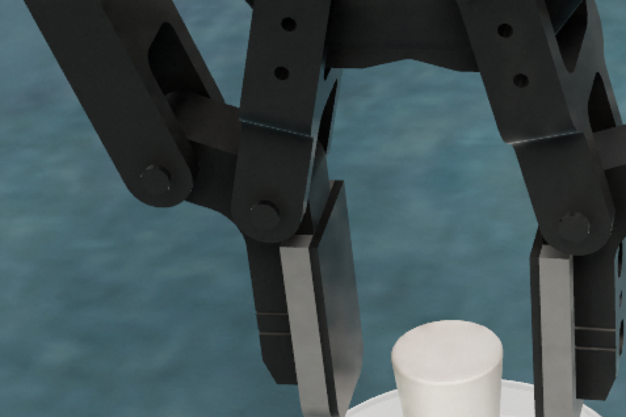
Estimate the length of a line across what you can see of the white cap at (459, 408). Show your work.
True size ≈ 1.7 cm
Edge pixels: (401, 408), (500, 408)
Apparent size = 500 − 401 = 99 px
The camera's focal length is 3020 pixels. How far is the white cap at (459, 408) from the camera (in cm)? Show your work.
Distance = focal length × true size ÷ apparent size = 3020 × 1.7 ÷ 99 = 51.9 cm
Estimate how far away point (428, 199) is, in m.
0.695
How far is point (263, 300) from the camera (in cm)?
51.8
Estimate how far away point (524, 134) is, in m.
0.478
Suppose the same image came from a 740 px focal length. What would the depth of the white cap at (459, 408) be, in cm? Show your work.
Distance = focal length × true size ÷ apparent size = 740 × 1.7 ÷ 99 = 12.7 cm
